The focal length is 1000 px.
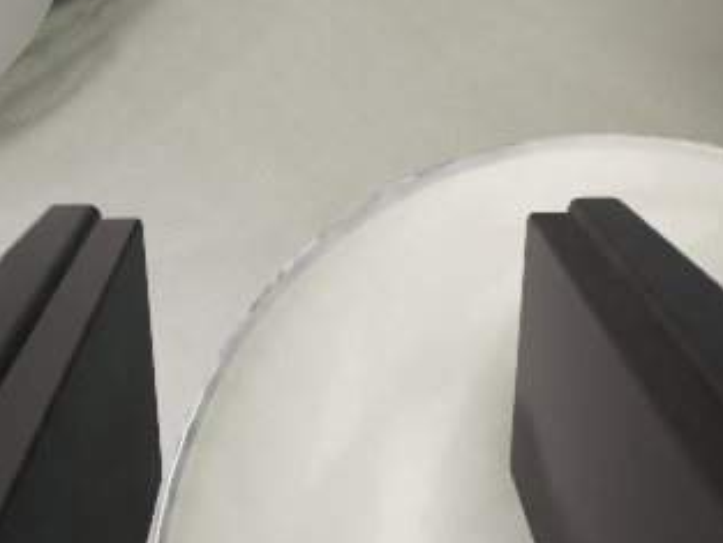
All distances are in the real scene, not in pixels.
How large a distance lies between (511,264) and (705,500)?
0.325 ft

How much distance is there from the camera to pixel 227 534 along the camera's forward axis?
0.115 m

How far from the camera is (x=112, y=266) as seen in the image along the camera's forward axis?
0.062 m

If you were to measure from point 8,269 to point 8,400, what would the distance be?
0.015 meters

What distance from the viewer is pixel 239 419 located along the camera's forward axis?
115mm

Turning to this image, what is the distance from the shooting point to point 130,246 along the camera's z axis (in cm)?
6.7

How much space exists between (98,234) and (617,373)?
3.6cm

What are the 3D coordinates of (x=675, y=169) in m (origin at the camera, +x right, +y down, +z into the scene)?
(0.041, -0.013, 0.133)

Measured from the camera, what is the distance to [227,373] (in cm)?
10.9

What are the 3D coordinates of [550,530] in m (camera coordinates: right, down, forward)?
(0.013, 0.017, 0.067)

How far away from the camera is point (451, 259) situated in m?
0.135

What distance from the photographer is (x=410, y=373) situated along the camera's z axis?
139 millimetres

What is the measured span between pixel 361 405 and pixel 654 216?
0.048m

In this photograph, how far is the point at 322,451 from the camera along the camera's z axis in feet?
0.428

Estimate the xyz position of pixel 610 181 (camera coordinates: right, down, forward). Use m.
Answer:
(0.033, -0.012, 0.134)

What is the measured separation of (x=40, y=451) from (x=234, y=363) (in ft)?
0.219

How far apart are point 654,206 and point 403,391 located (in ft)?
0.140

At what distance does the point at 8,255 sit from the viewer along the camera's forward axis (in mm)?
62
